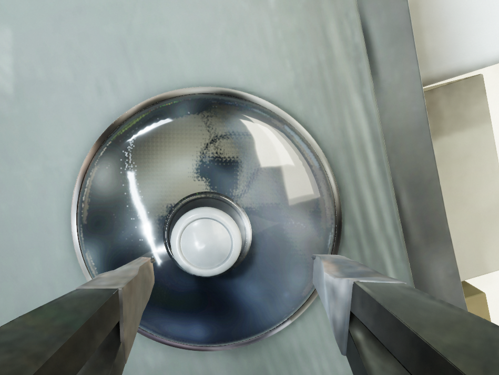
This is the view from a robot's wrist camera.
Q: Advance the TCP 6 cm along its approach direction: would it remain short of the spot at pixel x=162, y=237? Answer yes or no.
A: No.
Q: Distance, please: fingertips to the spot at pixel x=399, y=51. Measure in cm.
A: The gap is 11.6 cm.
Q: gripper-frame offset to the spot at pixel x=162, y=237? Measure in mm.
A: Go 30 mm to the left, 11 mm down and 27 mm forward.
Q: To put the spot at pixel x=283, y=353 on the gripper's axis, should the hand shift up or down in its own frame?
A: For pointing at the spot at pixel x=283, y=353, the required vertical shift in the tool frame is down.
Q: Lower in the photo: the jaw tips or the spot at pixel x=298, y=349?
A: In the photo, the spot at pixel x=298, y=349 appears lower than the jaw tips.
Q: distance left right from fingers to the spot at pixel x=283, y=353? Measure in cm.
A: From here, 2.5 cm to the right.
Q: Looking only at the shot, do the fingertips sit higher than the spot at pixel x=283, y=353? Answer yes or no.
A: Yes.
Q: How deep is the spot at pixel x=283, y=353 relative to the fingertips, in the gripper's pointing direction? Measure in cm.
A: About 2.0 cm.
